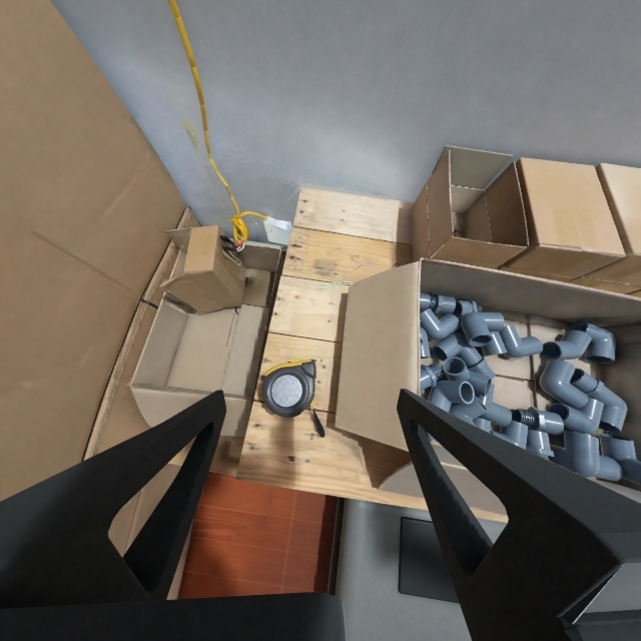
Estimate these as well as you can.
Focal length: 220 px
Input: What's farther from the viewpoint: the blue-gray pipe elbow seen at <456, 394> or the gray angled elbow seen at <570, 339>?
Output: Between the blue-gray pipe elbow seen at <456, 394> and the gray angled elbow seen at <570, 339>, the more distant from the lens is the gray angled elbow.
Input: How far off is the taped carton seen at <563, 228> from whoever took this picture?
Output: The distance from the camera to the taped carton seen at <563, 228> is 272 millimetres.
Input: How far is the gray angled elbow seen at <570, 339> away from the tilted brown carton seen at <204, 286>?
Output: The distance of the gray angled elbow seen at <570, 339> from the tilted brown carton seen at <204, 286> is about 593 millimetres.
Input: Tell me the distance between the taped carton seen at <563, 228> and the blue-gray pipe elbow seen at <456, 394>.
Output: Measured in 3D, the distance from the taped carton seen at <563, 228> to the blue-gray pipe elbow seen at <456, 394> is 248 millimetres.
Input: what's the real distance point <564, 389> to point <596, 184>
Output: The direct distance between point <564, 389> and point <596, 184> works out to 281 millimetres.
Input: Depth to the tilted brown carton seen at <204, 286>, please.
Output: The distance from the camera to the tilted brown carton seen at <204, 286> is 419 millimetres.
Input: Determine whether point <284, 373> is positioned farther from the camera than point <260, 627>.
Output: yes
